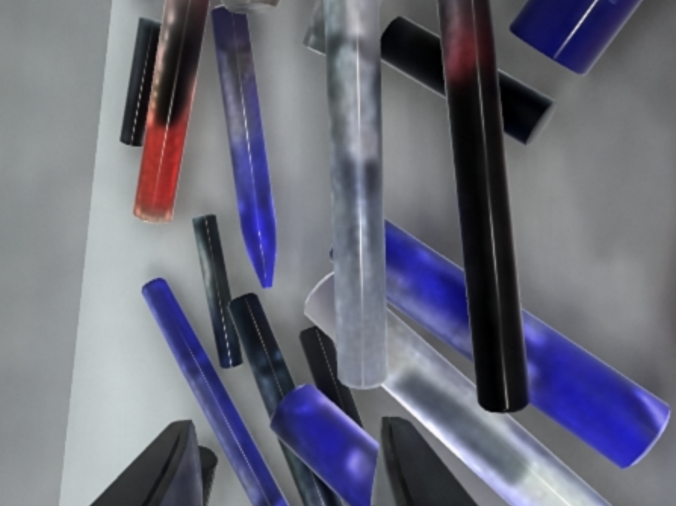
**Question:** depth from camera for the pen at (330, 438)
**Answer:** 163 mm

**Question:** Next, the distance between the spot at (344, 100) and the pen at (330, 438).
**Answer:** 81 mm

**Question:** Please tell me the depth of the spot at (549, 385) as seen from the camera.
**Answer:** 143 mm

**Question:** The spot at (457, 91) and the spot at (253, 301): which of them is farther from the lens?
**Answer:** the spot at (253, 301)

**Question:** What is the depth value of the spot at (545, 500)?
**Answer:** 150 mm

